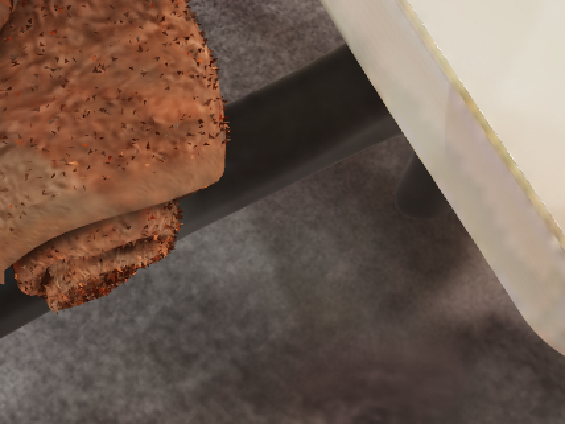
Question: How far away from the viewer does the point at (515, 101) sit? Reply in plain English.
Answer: 481 mm or so.

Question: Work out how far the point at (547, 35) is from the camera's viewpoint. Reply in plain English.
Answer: 499 mm from the camera.

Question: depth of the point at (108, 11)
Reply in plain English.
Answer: Close to 223 mm.

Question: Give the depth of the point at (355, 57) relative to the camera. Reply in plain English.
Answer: Estimated at 470 mm.

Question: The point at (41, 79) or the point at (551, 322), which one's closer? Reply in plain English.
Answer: The point at (41, 79) is closer to the camera.

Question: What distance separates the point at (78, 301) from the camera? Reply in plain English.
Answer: 241 mm from the camera.

